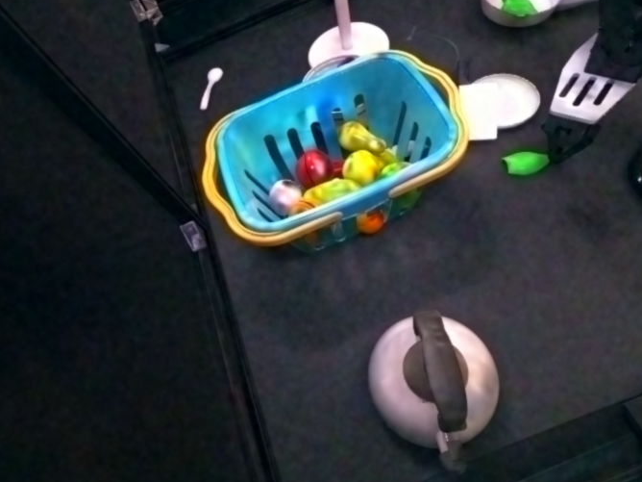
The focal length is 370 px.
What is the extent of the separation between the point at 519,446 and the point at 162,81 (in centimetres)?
77.6

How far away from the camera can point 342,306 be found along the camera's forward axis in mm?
438

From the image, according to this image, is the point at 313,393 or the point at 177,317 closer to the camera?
the point at 177,317

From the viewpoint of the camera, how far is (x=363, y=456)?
35.9 cm

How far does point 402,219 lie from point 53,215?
0.366 meters

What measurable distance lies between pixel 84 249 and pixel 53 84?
14.5cm

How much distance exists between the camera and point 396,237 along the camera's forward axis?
1.532 feet

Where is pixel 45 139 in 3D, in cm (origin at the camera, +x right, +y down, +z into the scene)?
(-20.8, -7.5, 28.1)

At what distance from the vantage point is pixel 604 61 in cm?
36.0

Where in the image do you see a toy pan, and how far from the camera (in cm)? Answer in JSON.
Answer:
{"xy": [546, 0], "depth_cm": 60.2}

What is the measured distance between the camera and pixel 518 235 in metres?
0.437

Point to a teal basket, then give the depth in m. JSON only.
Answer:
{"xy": [243, 139], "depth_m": 0.452}

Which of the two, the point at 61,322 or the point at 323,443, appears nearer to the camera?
the point at 61,322

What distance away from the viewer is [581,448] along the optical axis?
329mm

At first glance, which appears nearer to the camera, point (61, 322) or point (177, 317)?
point (61, 322)

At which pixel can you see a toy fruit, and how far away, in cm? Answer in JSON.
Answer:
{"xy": [317, 164], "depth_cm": 47.2}

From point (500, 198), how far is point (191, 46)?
644 millimetres

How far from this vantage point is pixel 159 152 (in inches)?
20.99

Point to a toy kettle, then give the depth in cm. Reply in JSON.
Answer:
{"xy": [440, 360], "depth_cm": 27.3}

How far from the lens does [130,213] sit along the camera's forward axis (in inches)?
14.24

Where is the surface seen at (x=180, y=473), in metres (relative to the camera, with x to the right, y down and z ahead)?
(-0.101, 0.168, 0.255)
